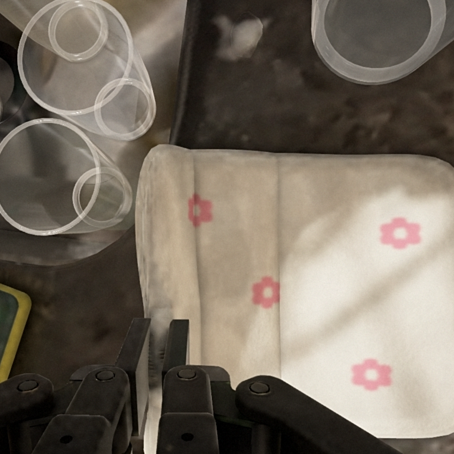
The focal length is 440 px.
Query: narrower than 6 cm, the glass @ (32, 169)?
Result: no
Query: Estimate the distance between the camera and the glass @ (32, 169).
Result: 35 cm
